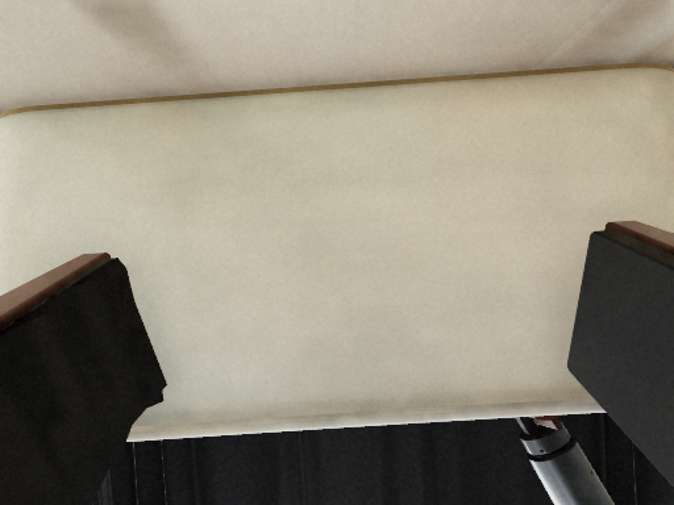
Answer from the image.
Q: depth from camera for the spot at (444, 441)
Round it.
A: 137 centimetres
Q: how far between the spot at (444, 441) and the spot at (140, 467)
Round it.
A: 119 centimetres
Q: Work out how far the spot at (461, 129) is from the camera's viewpoint. Round it.
A: 9 centimetres
Q: What's the z-distance of the spot at (215, 184) from the camera? Round it.
A: 9 centimetres
Q: Based on this photo, what's the distance between the spot at (461, 129) and the spot at (215, 184)? Round it.
A: 6 centimetres
